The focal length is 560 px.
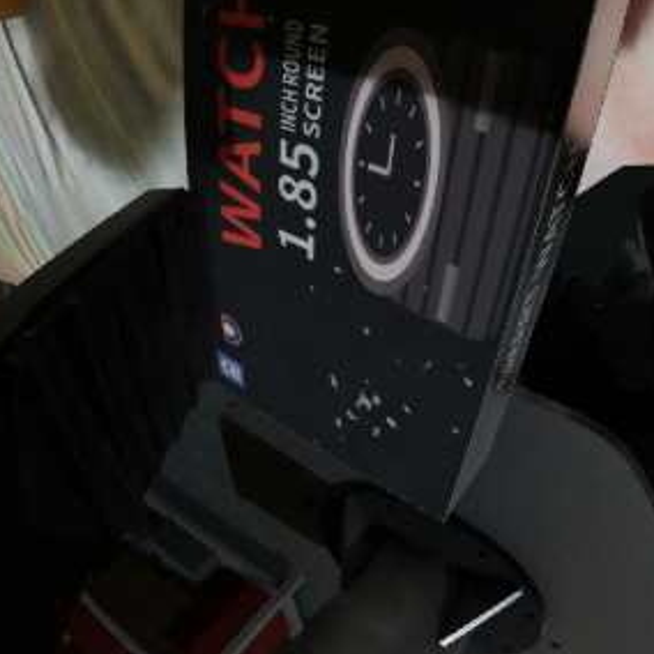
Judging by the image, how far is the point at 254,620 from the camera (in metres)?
1.384

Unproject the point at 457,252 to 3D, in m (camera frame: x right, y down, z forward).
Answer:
(0.025, -0.014, 0.104)

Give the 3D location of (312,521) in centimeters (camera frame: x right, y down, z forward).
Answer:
(-2.1, 21.4, 59.2)

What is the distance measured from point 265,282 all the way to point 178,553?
1.727 meters

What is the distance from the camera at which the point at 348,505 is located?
1.574 feet

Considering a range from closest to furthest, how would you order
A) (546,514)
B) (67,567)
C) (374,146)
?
1. (67,567)
2. (374,146)
3. (546,514)

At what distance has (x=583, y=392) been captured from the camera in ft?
1.552

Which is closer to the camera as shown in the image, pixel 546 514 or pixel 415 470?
pixel 415 470

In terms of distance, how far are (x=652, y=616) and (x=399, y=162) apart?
42.5 cm

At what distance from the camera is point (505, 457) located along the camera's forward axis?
1.167 ft

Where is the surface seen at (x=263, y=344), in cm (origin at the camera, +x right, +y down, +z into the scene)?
(-1.8, 0.5, 16.2)

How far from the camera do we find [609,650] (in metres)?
0.397

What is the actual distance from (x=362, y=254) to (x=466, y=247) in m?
0.026

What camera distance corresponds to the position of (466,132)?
9.0 centimetres

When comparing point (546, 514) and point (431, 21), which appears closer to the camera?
point (431, 21)

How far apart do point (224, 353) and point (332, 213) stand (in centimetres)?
7.6

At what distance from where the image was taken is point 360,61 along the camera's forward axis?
0.096m

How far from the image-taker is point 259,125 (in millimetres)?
120

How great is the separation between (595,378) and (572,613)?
21.3 centimetres

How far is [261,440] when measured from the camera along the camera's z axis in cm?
56.2

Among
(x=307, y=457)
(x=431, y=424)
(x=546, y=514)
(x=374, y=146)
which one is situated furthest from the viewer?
(x=307, y=457)

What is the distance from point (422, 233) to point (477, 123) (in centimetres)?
2.6

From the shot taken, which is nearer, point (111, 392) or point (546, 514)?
point (111, 392)
